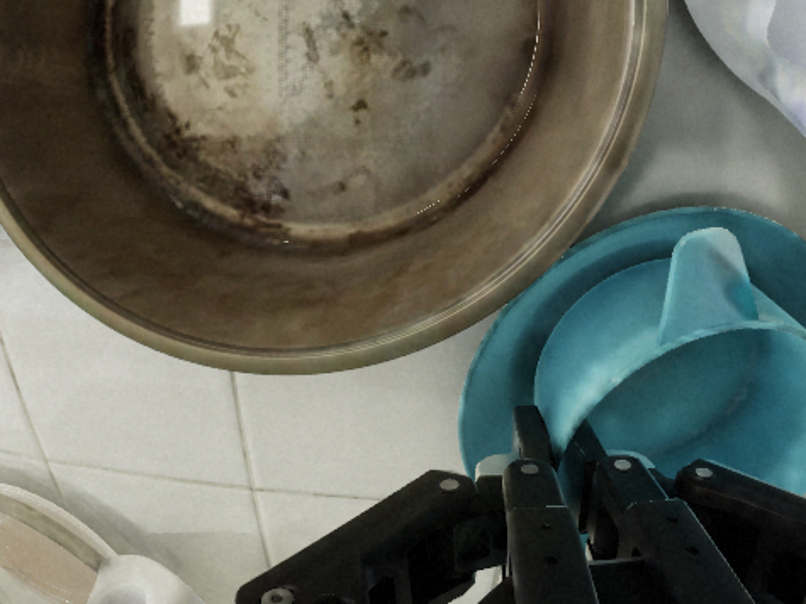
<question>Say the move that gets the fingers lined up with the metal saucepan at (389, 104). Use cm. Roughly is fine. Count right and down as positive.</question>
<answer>[-5, -10]</answer>
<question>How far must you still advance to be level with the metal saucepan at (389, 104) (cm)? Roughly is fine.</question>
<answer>1</answer>
